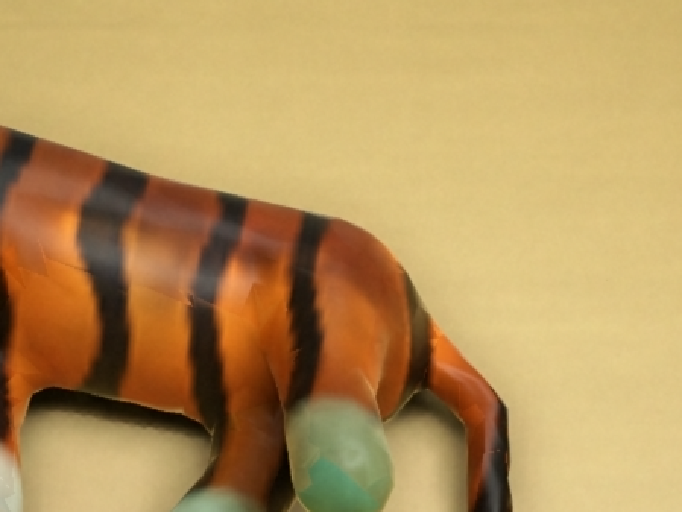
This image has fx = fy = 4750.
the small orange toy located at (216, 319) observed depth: 18 inches
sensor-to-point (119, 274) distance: 18 inches
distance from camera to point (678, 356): 19 inches
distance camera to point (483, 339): 19 inches
